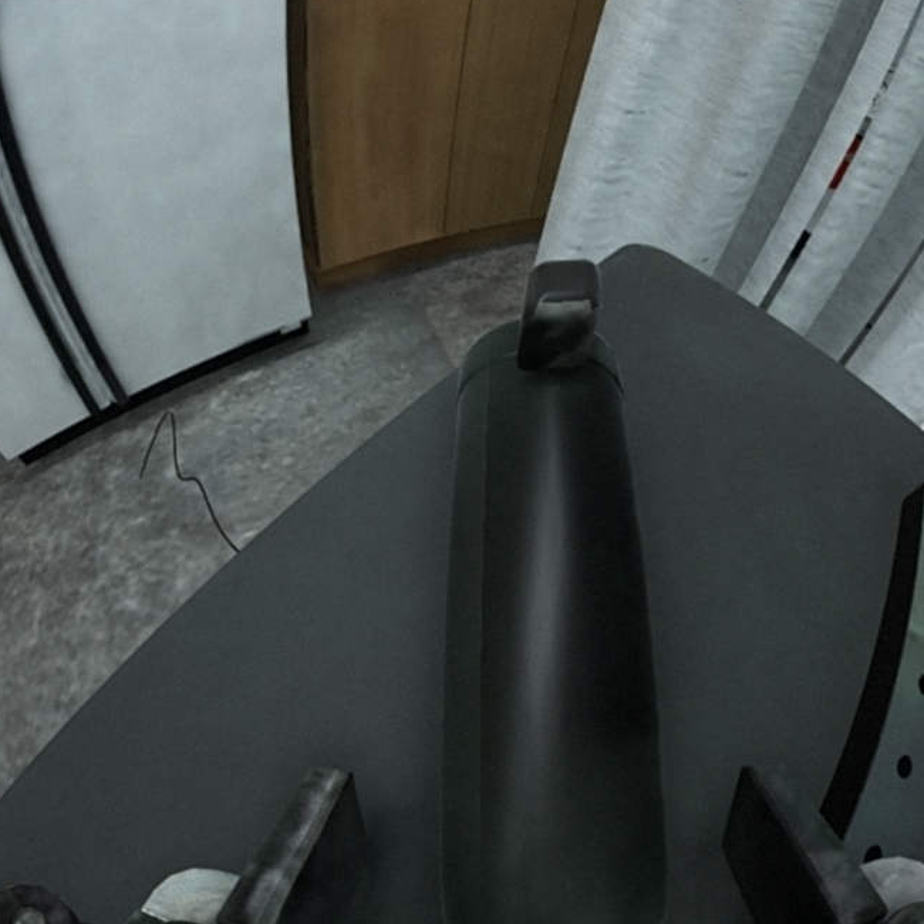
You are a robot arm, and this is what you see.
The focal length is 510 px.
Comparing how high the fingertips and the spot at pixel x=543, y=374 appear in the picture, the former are lower.
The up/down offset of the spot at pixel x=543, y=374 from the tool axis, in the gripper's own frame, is 3.0 inches up.
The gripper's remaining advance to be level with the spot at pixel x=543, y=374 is 1.3 inches.
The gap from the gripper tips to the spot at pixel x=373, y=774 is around 1.5 inches.
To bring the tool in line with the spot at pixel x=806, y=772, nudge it right.
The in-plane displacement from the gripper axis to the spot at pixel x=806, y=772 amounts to 2.7 inches right and 0.9 inches down.
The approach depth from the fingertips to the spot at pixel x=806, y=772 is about 0.9 inches.
